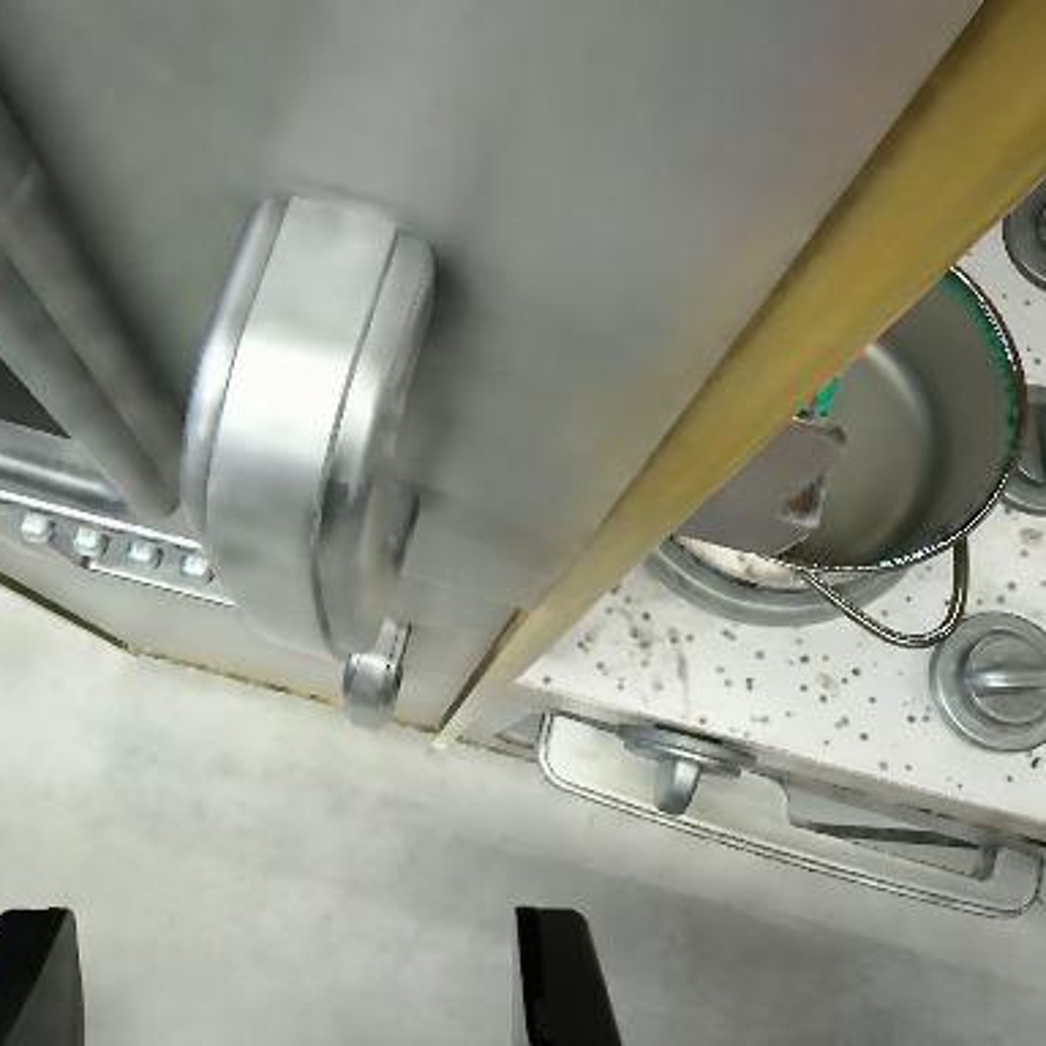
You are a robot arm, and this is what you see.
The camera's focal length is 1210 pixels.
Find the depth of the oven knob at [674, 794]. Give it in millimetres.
487 mm.

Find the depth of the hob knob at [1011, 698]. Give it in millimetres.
449 mm.

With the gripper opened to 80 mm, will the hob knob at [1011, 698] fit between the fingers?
Yep.

